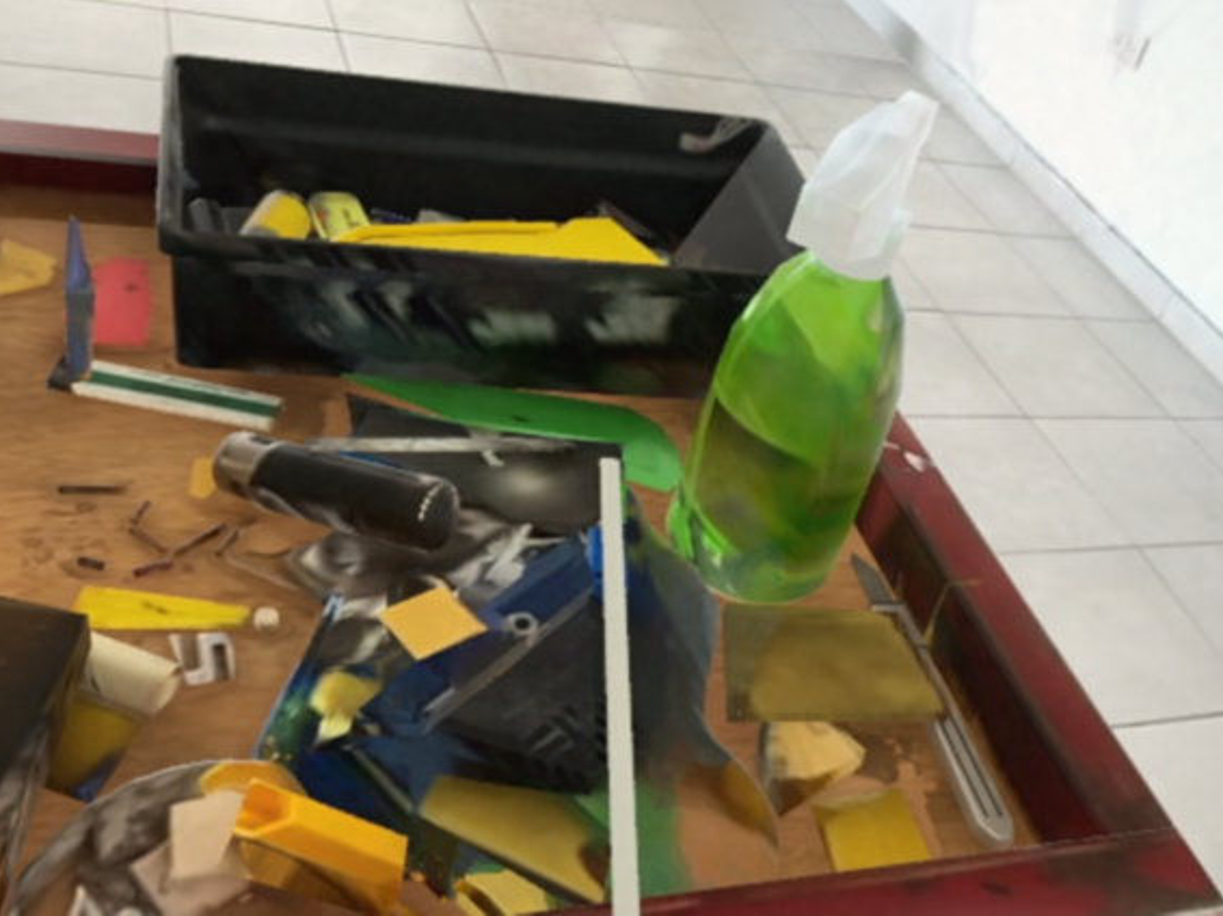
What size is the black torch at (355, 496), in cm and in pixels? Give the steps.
Real size ≈ 10.0 cm
Opposite edges: (213, 461), (457, 522)
Size in the image = √((457 - 213)² + (522 - 461)²) = 252 px
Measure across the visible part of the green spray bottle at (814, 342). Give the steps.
Real size ≈ 6.7 cm
Opposite edges: (741, 317), (902, 374)
Size in the image = √((902 - 741)² + (374 - 317)²) = 171 px
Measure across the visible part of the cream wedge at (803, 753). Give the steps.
Real size ≈ 2.9 cm
Opposite edges: (783, 721), (825, 789)
Size in the image = √((825 - 783)² + (789 - 721)²) = 80 px
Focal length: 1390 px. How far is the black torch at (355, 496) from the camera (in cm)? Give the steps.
Depth = focal length · real size / size in the image = 1390 · 10.0 / 252 = 55.2 cm
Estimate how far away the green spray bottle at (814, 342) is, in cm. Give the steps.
Depth = focal length · real size / size in the image = 1390 · 6.7 / 171 = 54.5 cm
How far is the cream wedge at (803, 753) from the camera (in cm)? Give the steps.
Depth = focal length · real size / size in the image = 1390 · 2.9 / 80 = 50.4 cm
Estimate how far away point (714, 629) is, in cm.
55.0
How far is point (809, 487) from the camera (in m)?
0.54
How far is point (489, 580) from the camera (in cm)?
51.0
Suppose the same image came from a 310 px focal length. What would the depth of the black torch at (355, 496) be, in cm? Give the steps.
Depth = focal length · real size / size in the image = 310 · 10.0 / 252 = 12.3 cm
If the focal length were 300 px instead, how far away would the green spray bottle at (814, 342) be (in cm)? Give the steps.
Depth = focal length · real size / size in the image = 300 · 6.7 / 171 = 11.8 cm
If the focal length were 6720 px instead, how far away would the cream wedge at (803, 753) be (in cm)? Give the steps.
Depth = focal length · real size / size in the image = 6720 · 2.9 / 80 = 243.6 cm
